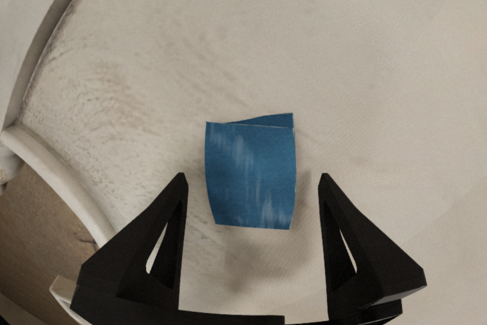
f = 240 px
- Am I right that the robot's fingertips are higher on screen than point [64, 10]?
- Nope.
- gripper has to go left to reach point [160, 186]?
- yep
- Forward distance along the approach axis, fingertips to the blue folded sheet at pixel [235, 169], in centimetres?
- 0.9cm along the approach axis.
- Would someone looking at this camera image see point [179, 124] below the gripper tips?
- Nope.
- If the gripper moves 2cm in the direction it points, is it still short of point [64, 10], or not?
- yep
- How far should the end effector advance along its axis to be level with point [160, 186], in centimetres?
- About 0.9cm, forward only.
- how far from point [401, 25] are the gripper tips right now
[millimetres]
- Roughly 133mm.
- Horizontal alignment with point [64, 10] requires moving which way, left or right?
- Hmm, left.
